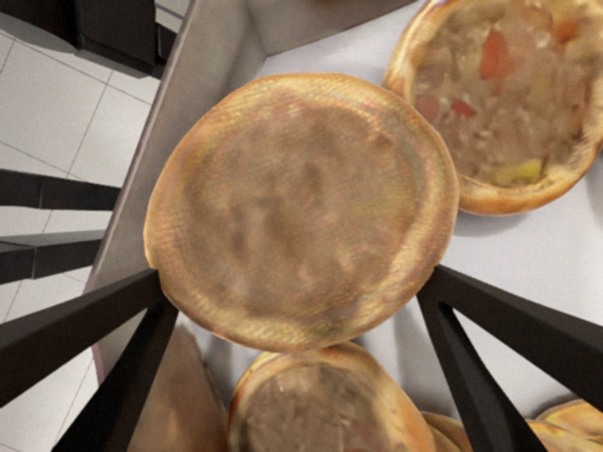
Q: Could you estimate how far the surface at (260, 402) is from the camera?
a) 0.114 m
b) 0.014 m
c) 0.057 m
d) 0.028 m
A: a)
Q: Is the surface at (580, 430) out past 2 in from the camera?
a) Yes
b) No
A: a)
